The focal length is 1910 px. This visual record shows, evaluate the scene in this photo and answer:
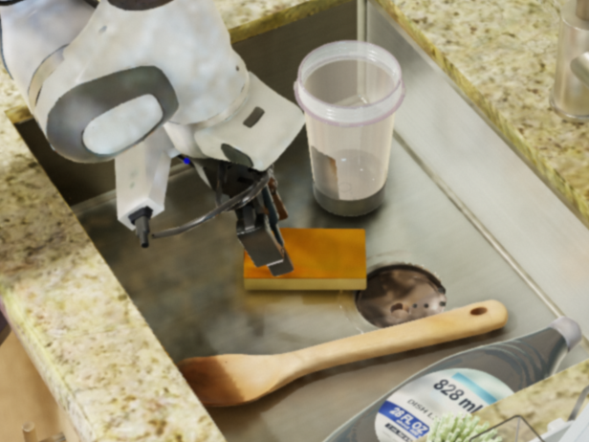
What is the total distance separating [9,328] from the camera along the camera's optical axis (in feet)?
5.742

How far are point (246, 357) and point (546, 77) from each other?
38.5 centimetres

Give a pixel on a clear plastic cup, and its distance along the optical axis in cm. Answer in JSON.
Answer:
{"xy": [349, 180], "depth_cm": 183.8}

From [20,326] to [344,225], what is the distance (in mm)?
409

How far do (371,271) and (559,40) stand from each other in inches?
11.75

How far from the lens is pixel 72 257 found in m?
1.634

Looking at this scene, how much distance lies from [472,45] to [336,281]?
0.261m

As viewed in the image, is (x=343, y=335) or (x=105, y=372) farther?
(x=343, y=335)

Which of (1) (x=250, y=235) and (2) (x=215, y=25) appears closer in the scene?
(2) (x=215, y=25)

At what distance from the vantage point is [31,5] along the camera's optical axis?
64.02 inches

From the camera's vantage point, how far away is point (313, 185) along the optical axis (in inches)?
74.54

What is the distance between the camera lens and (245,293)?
1815 millimetres

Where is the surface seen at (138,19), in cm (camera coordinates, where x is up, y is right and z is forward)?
(16.3, -12.7, 154.4)

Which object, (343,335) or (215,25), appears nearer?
(215,25)

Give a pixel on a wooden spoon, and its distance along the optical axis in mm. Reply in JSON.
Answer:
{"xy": [242, 380], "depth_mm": 1724}

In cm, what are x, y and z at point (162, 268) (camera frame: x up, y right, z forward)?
(-4.6, -12.8, 183.8)

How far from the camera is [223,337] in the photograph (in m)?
1.775

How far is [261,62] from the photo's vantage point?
1895 millimetres

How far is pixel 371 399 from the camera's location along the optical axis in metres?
1.721
